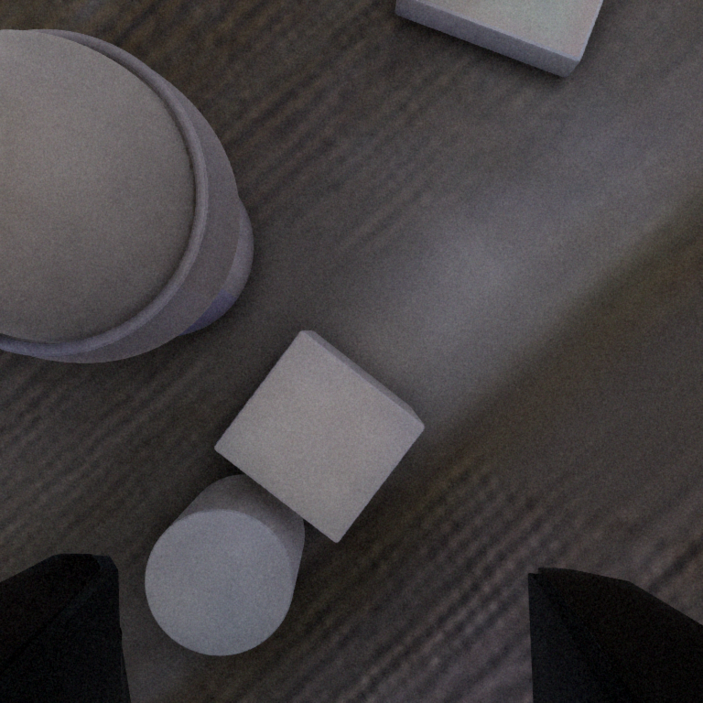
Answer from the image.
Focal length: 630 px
### Tell me the along-axis distance from the gripper's tips to the small cylinder at pixel (242, 586). I need it in millimeters. Leave out the unit.
39

### How should I move, left or right, to get my gripper in line with the small cylinder at pixel (242, 586)?
left

### How big is the sideways gap from the hand to the egg cup at pixel (209, 295), and which way in millimeters?
left: 20

### How far to go forward till I'm level with the egg cup at pixel (209, 295) in millimeters? Leave out the unit.
22

### Is pixel (231, 254) sitting left or right of the fingertips?
left

### Give the along-axis distance from the fingertip plane to the cube block at pixel (313, 399). I need it in millimeters. Leave out the unit.
38

### Q: in the gripper's frame, how should the end effector translate to align with the cube block at pixel (313, 399) in millimeters?
left: 4, then up: 29

